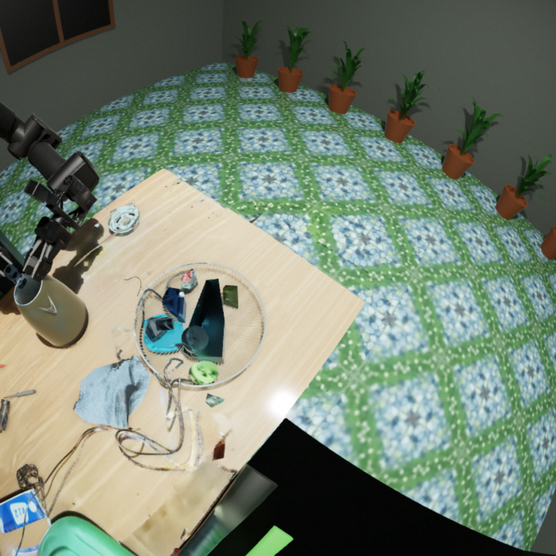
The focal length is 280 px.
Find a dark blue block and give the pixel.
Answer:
(175,300)

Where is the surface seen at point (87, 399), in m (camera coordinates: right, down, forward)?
(-0.459, 0.293, 0.531)

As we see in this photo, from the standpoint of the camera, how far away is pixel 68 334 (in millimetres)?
558

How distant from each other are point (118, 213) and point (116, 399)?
0.581m

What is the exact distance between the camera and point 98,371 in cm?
57.9

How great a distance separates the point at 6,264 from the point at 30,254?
1.757 feet

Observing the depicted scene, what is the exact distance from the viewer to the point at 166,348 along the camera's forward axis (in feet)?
2.062

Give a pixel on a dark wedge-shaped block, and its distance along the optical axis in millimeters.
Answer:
(209, 318), 637 millimeters

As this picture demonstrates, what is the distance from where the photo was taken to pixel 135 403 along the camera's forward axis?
52.1 cm

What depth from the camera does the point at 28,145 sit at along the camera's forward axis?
0.520 m

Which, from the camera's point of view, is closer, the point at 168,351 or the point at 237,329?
the point at 168,351

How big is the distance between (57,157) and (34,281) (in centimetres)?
32.4

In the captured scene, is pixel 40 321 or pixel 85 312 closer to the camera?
pixel 40 321

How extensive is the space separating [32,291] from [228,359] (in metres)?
0.544

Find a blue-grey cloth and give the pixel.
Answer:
(98,403)

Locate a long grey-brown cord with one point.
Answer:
(179, 414)

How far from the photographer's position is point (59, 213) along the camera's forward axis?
47.6cm

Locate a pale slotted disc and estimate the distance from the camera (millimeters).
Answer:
[124, 213], 820 millimeters

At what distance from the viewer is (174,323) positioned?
666 mm

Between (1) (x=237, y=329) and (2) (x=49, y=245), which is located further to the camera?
(1) (x=237, y=329)

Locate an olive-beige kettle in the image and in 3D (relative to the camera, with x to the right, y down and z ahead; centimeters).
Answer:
[57, 305], at (-50.0, 6.3, 50.6)

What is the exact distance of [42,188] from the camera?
404mm

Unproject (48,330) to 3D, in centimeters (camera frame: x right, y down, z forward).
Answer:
(-53.7, 12.3, 50.3)
